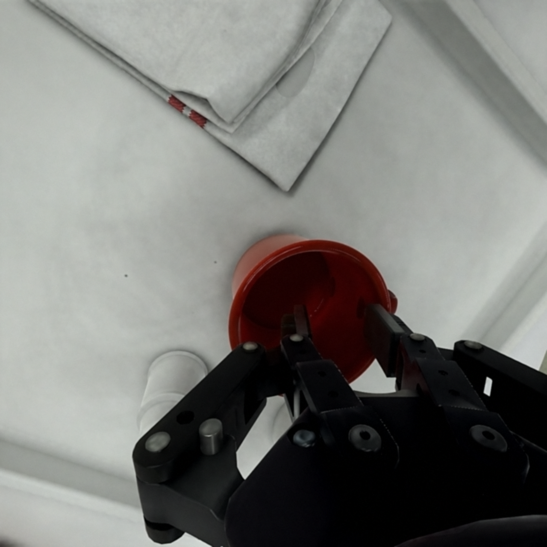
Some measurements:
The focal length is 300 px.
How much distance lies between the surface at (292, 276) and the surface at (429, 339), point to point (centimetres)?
approximately 12.8 cm
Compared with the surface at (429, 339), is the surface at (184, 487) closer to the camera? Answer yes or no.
yes
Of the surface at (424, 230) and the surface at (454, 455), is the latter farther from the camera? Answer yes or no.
no
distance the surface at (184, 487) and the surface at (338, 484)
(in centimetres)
approximately 3.5 cm
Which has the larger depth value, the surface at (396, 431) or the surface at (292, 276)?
the surface at (292, 276)
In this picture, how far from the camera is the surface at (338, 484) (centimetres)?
approximately 6.3 cm
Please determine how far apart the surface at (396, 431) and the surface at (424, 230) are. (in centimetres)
approximately 21.3 cm
